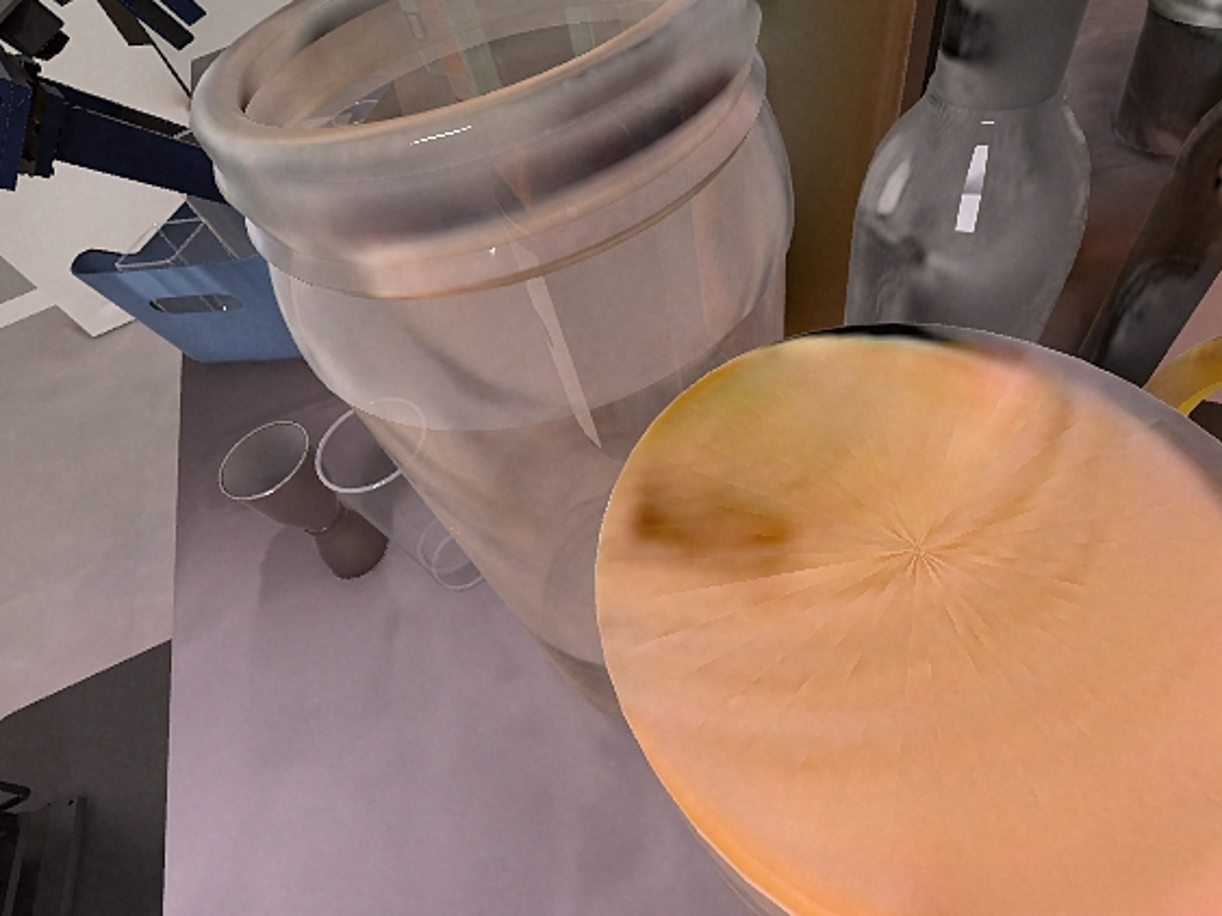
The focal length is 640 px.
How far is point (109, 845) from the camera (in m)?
0.794
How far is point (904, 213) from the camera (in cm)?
18.4
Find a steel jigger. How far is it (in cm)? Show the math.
Position in the image: (255, 472)
Edges: (239, 442), (386, 551)
Size in the image = √((386 − 239)² + (551 − 442)²) = 183 px
Real size ≈ 9.4 cm
Depth = focal length × real size ÷ size in the image = 640 × 9.4 ÷ 183 = 32.9 cm
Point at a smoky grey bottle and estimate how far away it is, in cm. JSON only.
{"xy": [964, 250], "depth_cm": 17.5}
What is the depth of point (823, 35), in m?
0.227
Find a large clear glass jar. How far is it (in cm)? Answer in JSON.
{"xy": [485, 176], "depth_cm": 8.1}
